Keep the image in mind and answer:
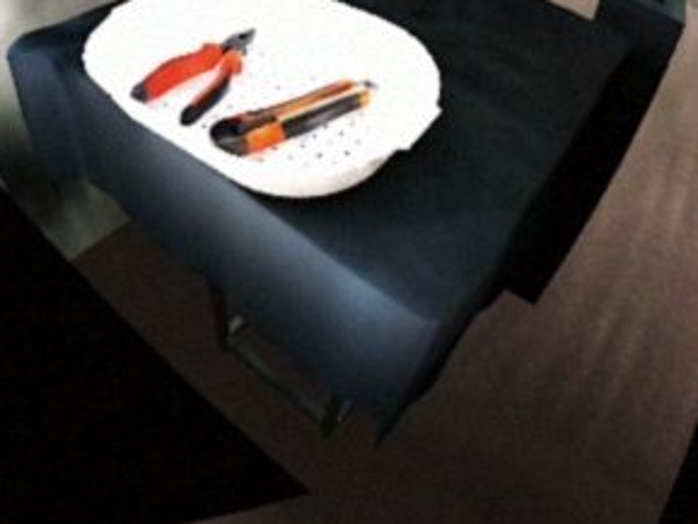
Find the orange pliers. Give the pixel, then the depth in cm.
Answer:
[228, 49], 47.7 cm

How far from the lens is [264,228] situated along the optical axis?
1.332 feet

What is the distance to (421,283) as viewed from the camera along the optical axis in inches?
14.47

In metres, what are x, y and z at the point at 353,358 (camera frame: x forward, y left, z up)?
(0.445, -0.005, -0.078)

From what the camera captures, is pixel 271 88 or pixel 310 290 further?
pixel 271 88

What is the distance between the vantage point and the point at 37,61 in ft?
1.629

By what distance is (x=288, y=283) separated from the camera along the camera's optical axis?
0.437 meters

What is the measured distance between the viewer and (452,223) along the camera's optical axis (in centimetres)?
40.1

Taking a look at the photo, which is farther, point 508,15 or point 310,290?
point 508,15

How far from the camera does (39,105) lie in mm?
534

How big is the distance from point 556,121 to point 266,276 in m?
0.302

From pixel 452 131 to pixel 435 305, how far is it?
0.175 m

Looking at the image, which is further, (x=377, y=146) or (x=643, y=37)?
(x=643, y=37)

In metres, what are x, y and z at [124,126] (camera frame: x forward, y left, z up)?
(0.493, 0.218, 0.131)

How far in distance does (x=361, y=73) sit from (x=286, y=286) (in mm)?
207

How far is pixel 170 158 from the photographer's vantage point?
0.451 m

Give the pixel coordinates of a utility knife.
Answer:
(288, 121)

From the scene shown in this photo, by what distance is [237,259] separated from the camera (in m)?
0.475

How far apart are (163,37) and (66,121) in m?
0.170
